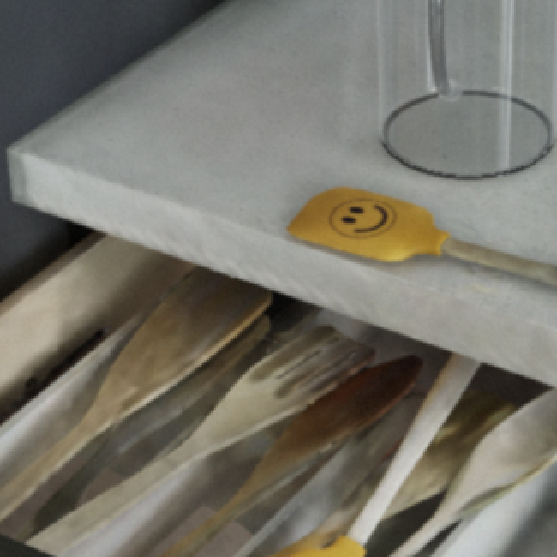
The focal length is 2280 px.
From where the picture was taken, the surface at (179, 263) is about 1.5 m away.
The segment joining the wooden turner at (156, 357) and the clear container at (446, 60) has a length of 0.3 m.
Seen from the camera, the clear container at (446, 60) lies at a depth of 1.3 m.
The segment joining the surface at (187, 365) and the surface at (467, 237) has a length of 0.2 m.
